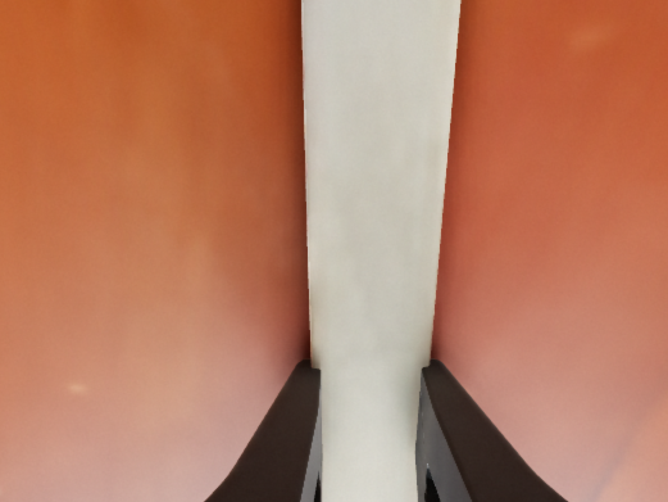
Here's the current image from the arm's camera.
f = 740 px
In terms of distance to the camera, which is greater: the surface at (x=142, y=485) or the surface at (x=301, y=375)? Answer in a sentence. The farther one is the surface at (x=142, y=485).
Depth reading at the surface at (x=287, y=302), in millimeters? Tell me briefly. Roughly 100 millimeters.
What's the distance from my viewpoint to the surface at (x=187, y=233), in millimeters? Answer in a sentence. It's roughly 94 millimeters from the lens.
